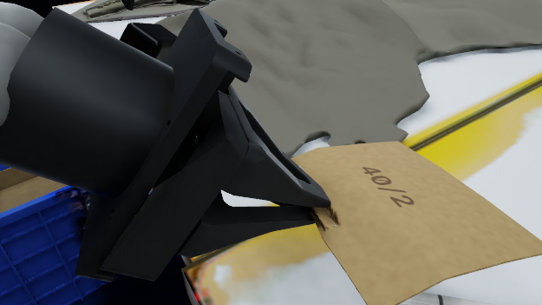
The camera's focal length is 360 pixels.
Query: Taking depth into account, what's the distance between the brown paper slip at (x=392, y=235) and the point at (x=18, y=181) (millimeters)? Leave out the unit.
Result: 1849
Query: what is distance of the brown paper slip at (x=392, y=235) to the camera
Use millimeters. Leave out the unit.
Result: 170
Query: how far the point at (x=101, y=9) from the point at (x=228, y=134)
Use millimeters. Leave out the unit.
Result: 931
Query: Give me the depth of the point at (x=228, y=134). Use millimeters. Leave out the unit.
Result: 121
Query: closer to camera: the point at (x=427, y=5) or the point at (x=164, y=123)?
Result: point at (x=164, y=123)
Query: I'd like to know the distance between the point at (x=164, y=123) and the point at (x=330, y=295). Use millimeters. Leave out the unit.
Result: 181
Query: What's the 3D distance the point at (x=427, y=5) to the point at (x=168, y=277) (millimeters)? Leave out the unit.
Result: 1074
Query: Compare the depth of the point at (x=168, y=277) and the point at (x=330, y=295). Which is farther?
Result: point at (x=168, y=277)
